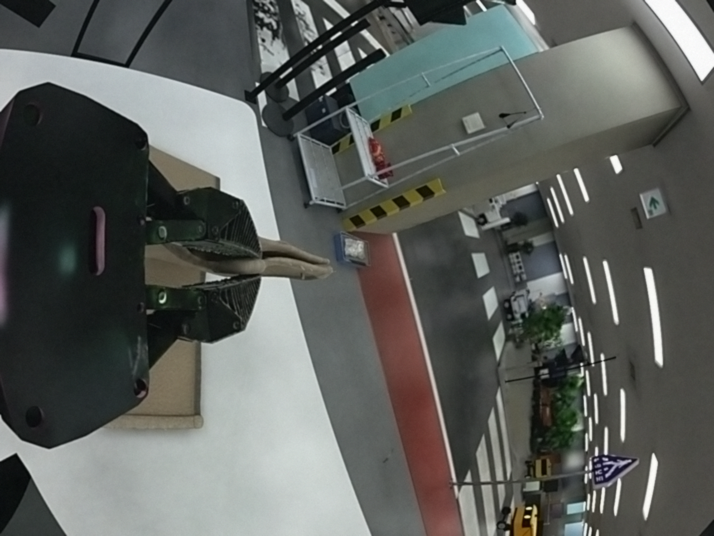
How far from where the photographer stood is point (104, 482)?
8.45 inches

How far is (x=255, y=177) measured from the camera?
0.576 metres

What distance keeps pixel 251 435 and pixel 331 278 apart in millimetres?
1628

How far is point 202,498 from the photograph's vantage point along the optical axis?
0.309 metres

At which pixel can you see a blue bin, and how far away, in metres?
(346, 252), 2.125 metres

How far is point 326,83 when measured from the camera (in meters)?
1.769

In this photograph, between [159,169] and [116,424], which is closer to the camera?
[116,424]

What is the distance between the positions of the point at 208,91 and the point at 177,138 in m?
0.157

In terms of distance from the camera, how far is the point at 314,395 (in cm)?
54.8

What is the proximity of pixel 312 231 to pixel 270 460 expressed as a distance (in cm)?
167.7

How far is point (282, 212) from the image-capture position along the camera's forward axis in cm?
180.6

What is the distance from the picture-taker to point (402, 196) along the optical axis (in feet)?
6.766

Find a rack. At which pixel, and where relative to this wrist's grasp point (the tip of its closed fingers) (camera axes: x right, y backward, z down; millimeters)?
(318, 178), offset (-197, -1870, -614)

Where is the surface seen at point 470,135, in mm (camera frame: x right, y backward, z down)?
(736, -1795, -855)

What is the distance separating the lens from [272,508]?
387 millimetres

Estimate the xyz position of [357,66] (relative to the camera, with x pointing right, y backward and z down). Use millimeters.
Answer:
(5, -1652, -1252)

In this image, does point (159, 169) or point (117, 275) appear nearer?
point (117, 275)

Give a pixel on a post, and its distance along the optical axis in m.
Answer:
(361, 66), 1.646 m

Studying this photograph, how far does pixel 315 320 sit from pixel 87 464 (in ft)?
5.192

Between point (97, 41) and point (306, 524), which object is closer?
point (306, 524)
